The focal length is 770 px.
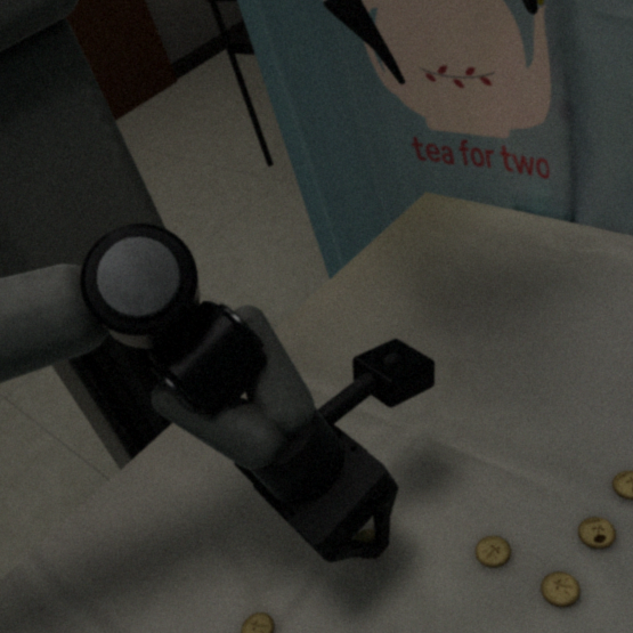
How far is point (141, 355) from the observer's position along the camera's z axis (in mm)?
986

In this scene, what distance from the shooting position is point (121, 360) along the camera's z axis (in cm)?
96.4

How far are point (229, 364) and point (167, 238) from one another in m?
0.081

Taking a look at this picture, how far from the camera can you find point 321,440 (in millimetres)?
479

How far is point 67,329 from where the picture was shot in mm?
419

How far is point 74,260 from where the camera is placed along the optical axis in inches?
29.48

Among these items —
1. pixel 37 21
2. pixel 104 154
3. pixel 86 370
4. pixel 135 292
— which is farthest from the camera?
pixel 86 370

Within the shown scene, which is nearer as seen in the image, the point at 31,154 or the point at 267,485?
the point at 267,485

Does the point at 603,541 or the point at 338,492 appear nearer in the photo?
the point at 338,492

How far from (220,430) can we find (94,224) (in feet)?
1.222

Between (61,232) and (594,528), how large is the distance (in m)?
0.526

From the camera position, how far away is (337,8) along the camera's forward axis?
45.7 cm

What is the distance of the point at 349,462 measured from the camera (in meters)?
0.502

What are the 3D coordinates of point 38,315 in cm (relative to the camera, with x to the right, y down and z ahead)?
(-15.0, -0.1, 41.4)

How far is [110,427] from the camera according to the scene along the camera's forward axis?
1008 mm

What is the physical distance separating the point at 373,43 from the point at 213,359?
0.724ft

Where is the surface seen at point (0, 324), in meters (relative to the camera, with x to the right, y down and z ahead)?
(-0.169, 0.004, 0.410)
